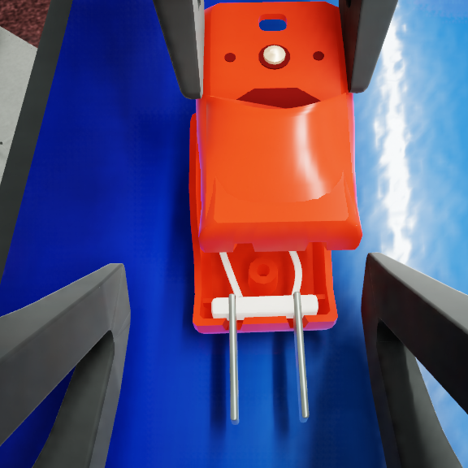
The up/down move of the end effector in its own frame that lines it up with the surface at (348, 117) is 3.4 centimeters up.
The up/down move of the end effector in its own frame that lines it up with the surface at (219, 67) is 4.1 centimeters up.
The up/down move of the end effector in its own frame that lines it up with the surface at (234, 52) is 4.3 centimeters up.
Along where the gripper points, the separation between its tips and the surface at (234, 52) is 1.7 centimeters.
